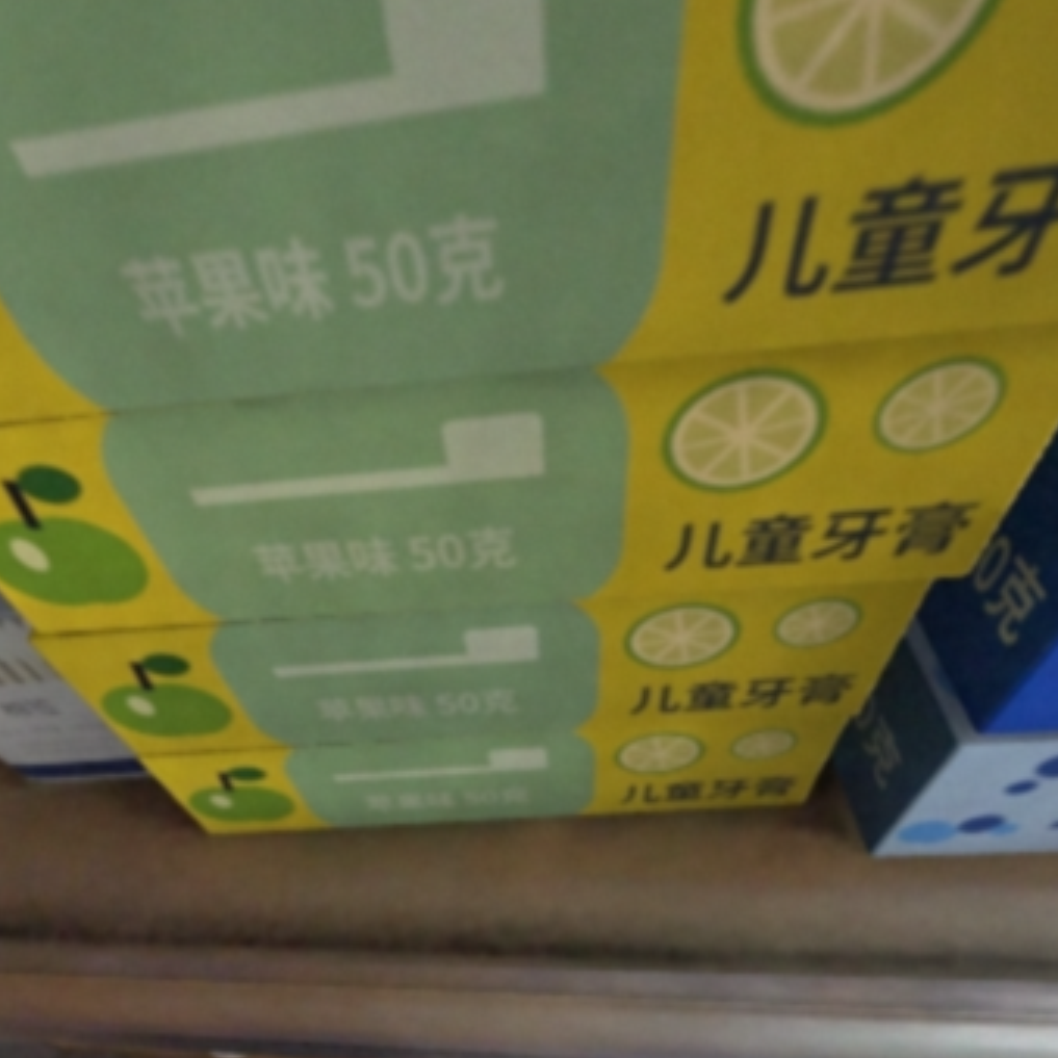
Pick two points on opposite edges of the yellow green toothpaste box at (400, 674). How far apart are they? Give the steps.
Real span ≈ 14.3 cm
Edge pixels: (78, 692), (895, 647)
Span in pixels = √((895 - 78)² + (692 - 647)²) = 818 px
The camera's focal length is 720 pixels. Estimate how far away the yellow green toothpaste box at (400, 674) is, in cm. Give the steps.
Distance from the camera = focal length × real span / span in pixels = 720 × 14.3 / 818 = 12.6 cm
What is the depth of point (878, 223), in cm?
6.3
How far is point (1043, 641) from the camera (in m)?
0.101
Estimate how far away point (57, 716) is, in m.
0.175
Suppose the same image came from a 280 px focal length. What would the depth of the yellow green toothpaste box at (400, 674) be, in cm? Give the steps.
Distance from the camera = focal length × real span / span in pixels = 280 × 14.3 / 818 = 4.9 cm
